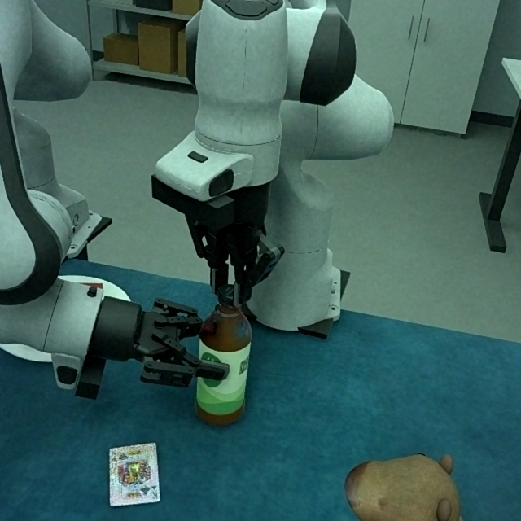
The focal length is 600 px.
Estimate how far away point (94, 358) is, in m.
0.760
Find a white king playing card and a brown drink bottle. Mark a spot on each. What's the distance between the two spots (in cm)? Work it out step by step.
White king playing card: at (125, 486), depth ≈ 71.2 cm
Brown drink bottle: at (217, 334), depth ≈ 73.6 cm
Gap in the image plane ≈ 20.5 cm
Depth gap = 73.6 - 71.2 = 2.4 cm
Straight-line distance = √(gap in the image plane² + depth gap²) = √(20.5² + 2.4²) = 20.6 cm
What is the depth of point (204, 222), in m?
0.587
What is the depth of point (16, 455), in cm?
73.6
